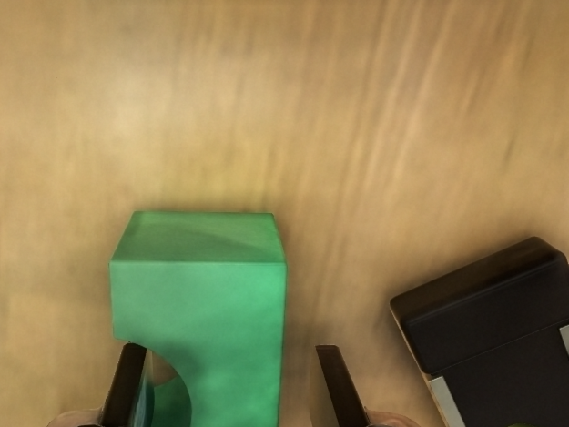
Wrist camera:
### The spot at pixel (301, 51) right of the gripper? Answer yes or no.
Yes.

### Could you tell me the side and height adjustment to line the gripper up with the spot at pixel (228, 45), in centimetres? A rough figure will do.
Left by 0 cm / up by 8 cm.

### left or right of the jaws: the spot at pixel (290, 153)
Right.

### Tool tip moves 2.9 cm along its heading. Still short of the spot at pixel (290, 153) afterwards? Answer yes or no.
No.

